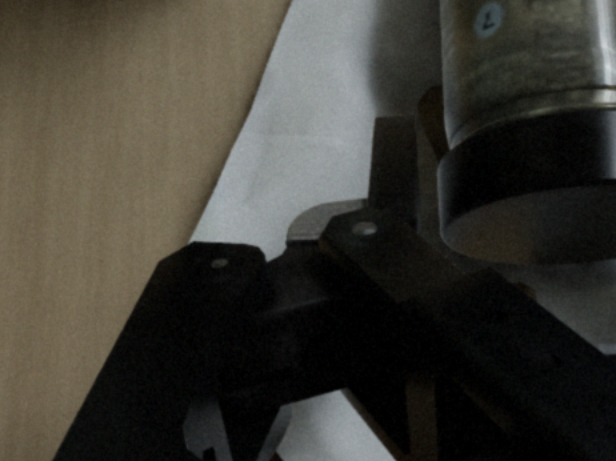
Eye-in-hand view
What's the lateral misalignment of pixel [362, 113] relative to the jaws in cm? Roughly is fine. Return JSON. Positive means left.
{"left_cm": 4}
How far does the hand have to reach forward to get level with pixel [362, 113] in cm? Roughly is fine. Return JSON.
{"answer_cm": 3}
